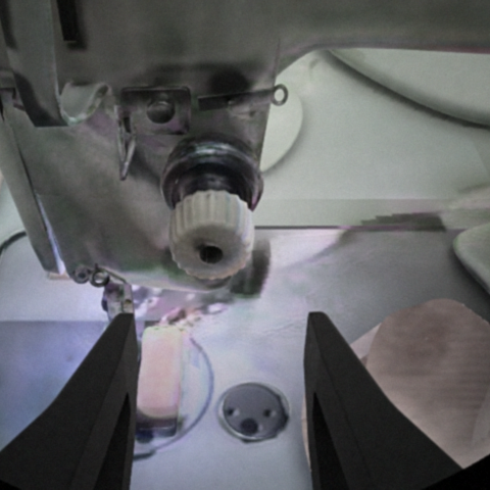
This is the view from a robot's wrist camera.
What's the distance to the sewing machine tension knob seen at (203,238) from the camera position?
[A] 153 mm
[B] 1439 mm
[C] 323 mm
[D] 682 mm
Answer: A
For a two-finger grasp, how wide is the sewing machine tension knob seen at (203,238)?
[A] 18 mm
[B] 40 mm
[C] 4 mm
[D] 8 mm
Answer: A
